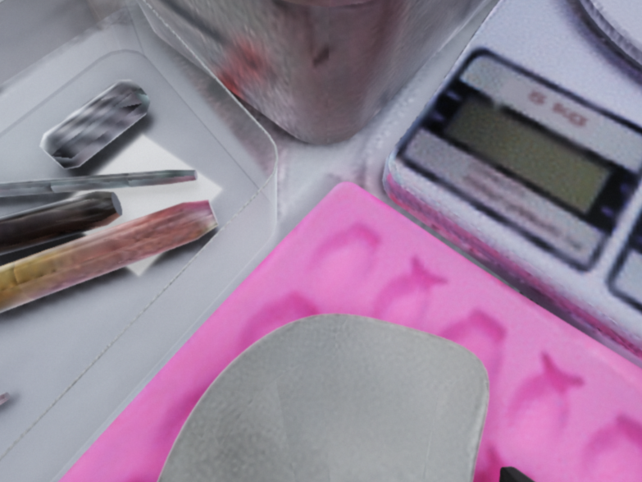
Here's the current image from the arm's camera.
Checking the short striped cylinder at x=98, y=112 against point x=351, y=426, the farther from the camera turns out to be the short striped cylinder at x=98, y=112.
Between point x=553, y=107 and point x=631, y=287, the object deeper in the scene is point x=553, y=107.
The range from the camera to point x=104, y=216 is 129 mm.
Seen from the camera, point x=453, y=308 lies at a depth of 122 mm.
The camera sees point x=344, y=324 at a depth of 111 mm.
